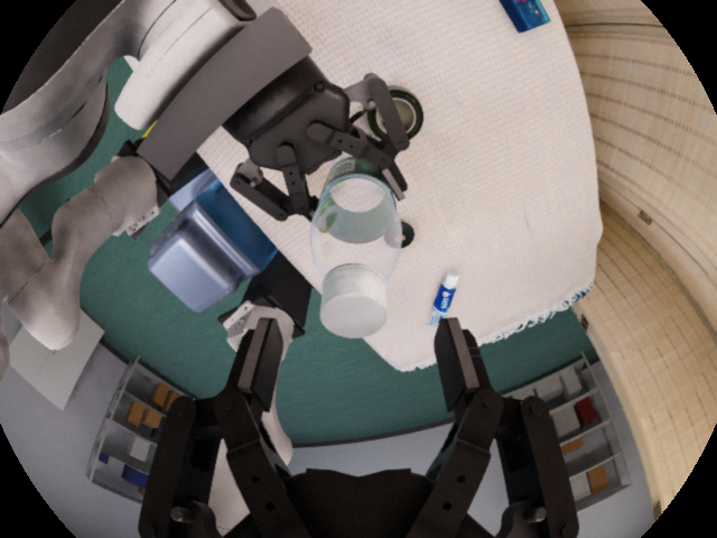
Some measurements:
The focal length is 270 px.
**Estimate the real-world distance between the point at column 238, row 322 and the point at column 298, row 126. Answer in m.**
0.643

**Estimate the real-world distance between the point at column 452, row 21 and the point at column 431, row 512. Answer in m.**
0.528

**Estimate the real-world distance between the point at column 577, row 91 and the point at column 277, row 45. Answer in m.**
0.580

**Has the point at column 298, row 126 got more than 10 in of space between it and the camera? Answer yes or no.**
No.

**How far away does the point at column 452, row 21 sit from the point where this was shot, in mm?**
280

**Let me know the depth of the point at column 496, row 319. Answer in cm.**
71.0

